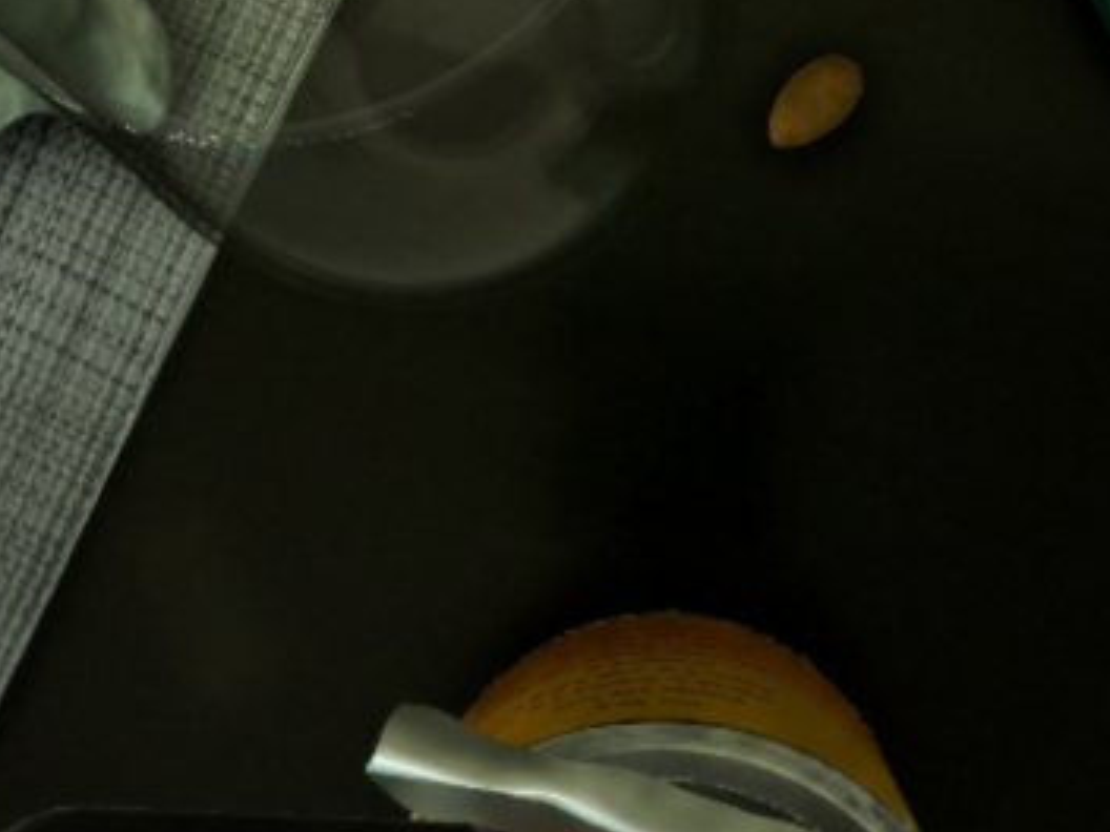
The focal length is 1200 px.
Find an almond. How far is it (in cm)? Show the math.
Location: (812, 92)
Opposite edges: (773, 144), (854, 63)
Span in pixels = sqrt((854 - 773)^2 + (144 - 63)^2) = 115 px
Real span ≈ 1.9 cm
Depth = focal length * real span / span in pixels = 1200 * 1.9 / 115 = 19.8 cm
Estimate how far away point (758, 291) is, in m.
0.212
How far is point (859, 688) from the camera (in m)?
0.213
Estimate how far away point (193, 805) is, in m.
0.213
